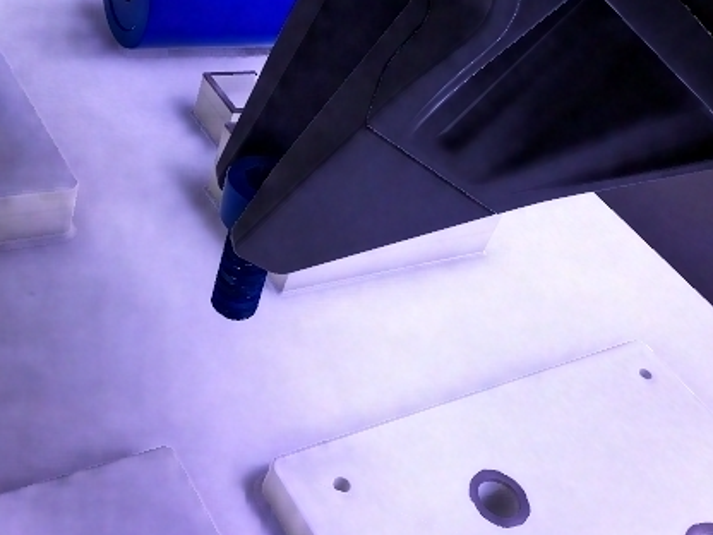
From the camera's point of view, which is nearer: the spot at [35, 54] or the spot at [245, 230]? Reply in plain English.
Between the spot at [35, 54] and the spot at [245, 230], the one more in the foreground is the spot at [245, 230].

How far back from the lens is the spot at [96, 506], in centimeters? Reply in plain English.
The spot at [96, 506] is at a depth of 15.3 centimetres.

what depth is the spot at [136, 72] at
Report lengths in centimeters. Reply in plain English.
The scene depth at the spot at [136, 72] is 26.7 centimetres.

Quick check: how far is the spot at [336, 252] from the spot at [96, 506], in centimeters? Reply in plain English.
A straight line from the spot at [336, 252] to the spot at [96, 506] would be 5.7 centimetres long.

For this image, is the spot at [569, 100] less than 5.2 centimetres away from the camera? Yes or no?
No

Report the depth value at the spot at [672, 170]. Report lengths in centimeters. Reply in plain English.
From the viewpoint of this photo, the spot at [672, 170] is 12.7 centimetres away.

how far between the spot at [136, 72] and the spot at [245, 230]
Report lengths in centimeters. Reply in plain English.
Measured in 3D, the distance from the spot at [136, 72] to the spot at [245, 230] is 14.4 centimetres.

